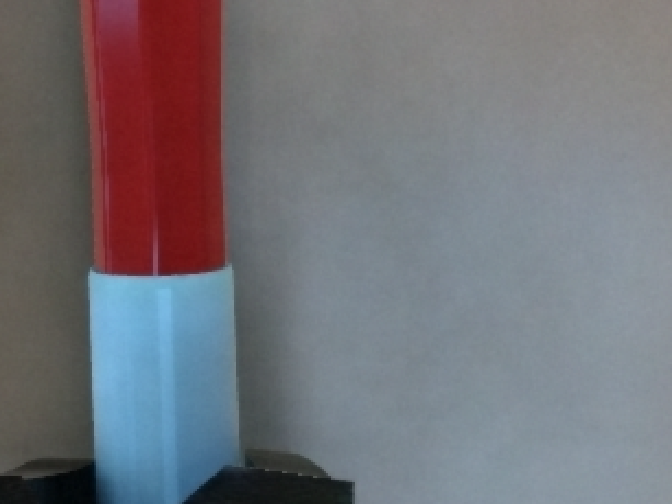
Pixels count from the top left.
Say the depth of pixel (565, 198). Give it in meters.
approximately 0.141 m
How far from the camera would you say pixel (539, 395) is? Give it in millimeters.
approximately 145 mm
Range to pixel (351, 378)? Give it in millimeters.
approximately 143 mm
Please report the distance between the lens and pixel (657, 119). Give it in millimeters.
approximately 140 mm
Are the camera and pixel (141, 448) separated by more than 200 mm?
nope
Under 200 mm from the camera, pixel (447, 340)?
yep
